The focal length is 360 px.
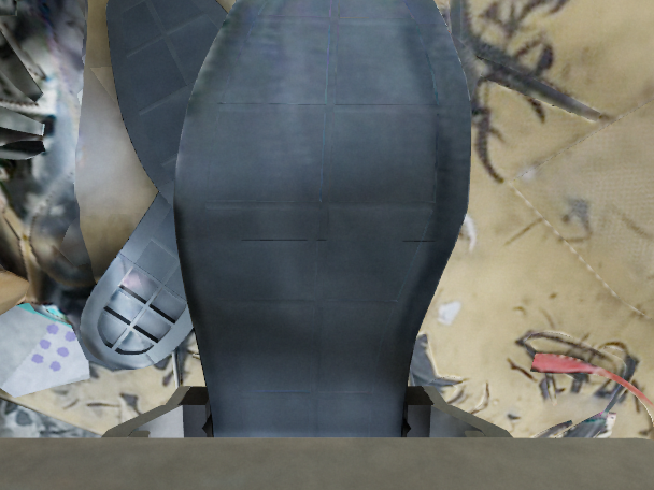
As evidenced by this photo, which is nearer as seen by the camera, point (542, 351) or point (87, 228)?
point (87, 228)

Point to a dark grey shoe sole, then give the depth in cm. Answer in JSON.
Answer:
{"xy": [358, 104], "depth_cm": 12.9}

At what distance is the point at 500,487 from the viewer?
78mm

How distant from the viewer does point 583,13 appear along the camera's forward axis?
245mm

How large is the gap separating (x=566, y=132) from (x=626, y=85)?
0.150 feet

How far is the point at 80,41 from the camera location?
224mm

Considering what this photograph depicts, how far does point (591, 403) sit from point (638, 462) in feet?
0.86

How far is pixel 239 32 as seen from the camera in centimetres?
13.1

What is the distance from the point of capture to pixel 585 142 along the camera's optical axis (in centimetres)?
25.7

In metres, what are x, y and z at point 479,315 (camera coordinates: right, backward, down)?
(0.113, -0.278, 0.054)

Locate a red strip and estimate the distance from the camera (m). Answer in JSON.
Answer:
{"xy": [551, 365], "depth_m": 0.286}

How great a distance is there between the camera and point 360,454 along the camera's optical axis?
8.6cm

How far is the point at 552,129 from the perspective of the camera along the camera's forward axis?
0.26 meters

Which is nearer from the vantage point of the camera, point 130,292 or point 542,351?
point 130,292

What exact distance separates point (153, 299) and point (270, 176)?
0.536 ft

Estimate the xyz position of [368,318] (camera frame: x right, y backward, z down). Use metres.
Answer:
(0.014, -0.128, 0.026)

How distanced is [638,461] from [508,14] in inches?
9.92

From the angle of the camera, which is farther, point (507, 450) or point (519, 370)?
point (519, 370)

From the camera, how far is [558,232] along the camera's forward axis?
268mm
